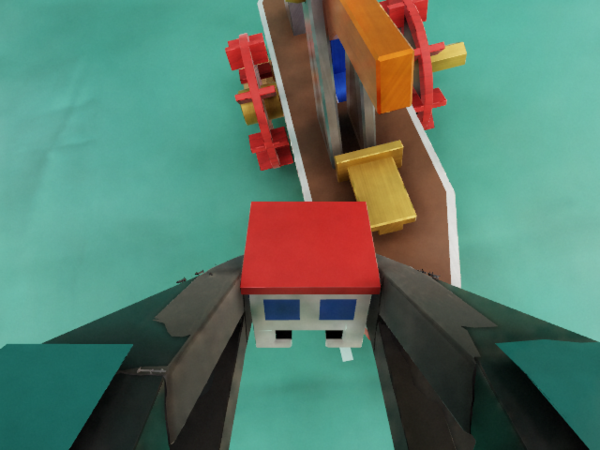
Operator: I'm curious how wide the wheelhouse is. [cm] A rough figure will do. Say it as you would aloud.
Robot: three centimetres
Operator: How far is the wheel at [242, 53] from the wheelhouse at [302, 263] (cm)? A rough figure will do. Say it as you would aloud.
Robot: twelve centimetres
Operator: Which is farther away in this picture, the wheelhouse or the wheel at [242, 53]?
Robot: the wheel
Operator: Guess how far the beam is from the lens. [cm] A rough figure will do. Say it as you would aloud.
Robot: nine centimetres
